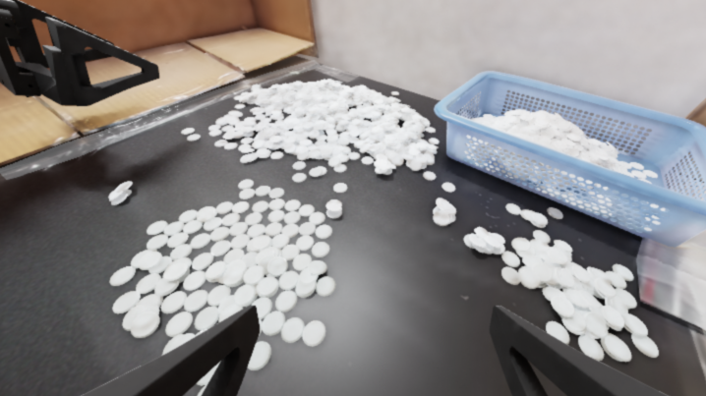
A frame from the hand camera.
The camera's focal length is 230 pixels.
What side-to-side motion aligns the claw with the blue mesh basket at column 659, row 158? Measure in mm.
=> 382 millimeters to the right to line up with the blue mesh basket at column 659, row 158.
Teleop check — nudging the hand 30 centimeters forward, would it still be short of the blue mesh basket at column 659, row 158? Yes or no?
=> no
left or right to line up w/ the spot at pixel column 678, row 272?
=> Right!
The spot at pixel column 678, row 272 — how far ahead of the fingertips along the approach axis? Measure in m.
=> 0.094 meters or so.
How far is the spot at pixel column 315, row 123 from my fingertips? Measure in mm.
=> It's 300 millimeters.
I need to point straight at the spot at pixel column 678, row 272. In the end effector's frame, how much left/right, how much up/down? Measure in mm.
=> The sideways and vertical offset from the gripper's axis to the spot at pixel column 678, row 272 is 267 millimeters to the right and 47 millimeters down.
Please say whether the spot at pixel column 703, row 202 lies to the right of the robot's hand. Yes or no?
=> yes
